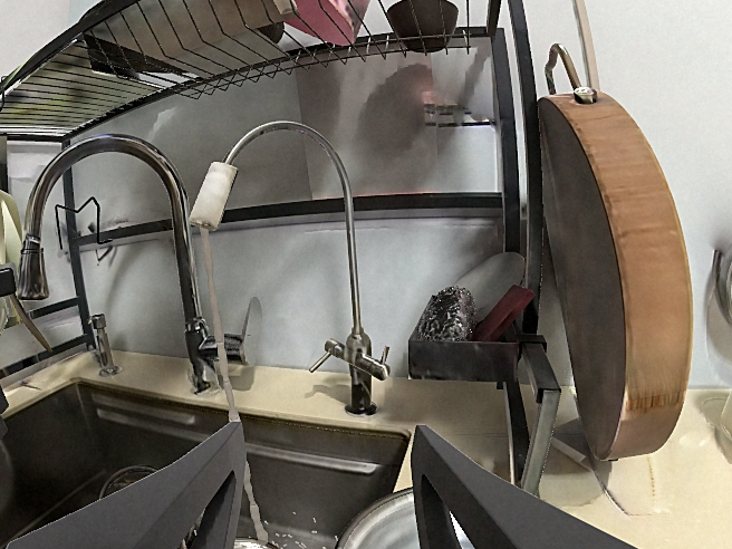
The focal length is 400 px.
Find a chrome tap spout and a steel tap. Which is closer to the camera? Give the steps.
Chrome tap spout: at (68, 156), depth: about 40.2 cm
Steel tap: at (363, 389), depth: about 47.5 cm
Comparison: 40.2 < 47.5
Answer: chrome tap spout
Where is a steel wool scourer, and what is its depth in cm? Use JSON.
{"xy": [456, 306], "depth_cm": 35.6}
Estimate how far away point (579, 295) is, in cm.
29.6
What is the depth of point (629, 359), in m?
0.18
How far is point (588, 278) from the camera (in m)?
0.25
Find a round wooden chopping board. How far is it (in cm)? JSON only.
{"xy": [617, 253], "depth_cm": 17.1}
